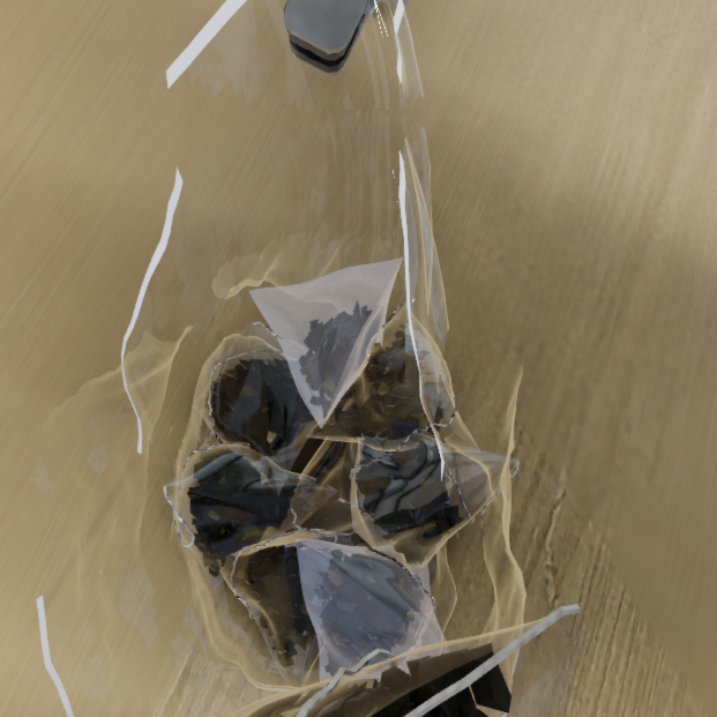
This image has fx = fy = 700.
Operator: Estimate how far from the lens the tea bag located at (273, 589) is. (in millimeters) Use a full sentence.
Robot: The depth of the tea bag located at (273, 589) is 201 millimetres.
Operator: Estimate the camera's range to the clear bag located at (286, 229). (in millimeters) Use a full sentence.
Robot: The clear bag located at (286, 229) has a depth from the camera of 218 millimetres.
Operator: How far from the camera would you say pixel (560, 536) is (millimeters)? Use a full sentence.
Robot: Pixel (560, 536) has a depth from the camera of 240 millimetres.
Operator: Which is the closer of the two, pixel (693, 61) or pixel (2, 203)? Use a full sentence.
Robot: Comparing pixel (693, 61) and pixel (2, 203), the smaller distance from the camera belongs to pixel (2, 203).
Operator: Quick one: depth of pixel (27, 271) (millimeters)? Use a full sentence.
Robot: The distance from the camera to pixel (27, 271) is 263 millimetres.
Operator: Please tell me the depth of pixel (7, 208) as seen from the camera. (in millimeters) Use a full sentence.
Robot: Pixel (7, 208) appears at a camera distance of 272 millimetres.
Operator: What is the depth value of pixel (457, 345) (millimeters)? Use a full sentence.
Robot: The photo places pixel (457, 345) at a depth of 262 millimetres.
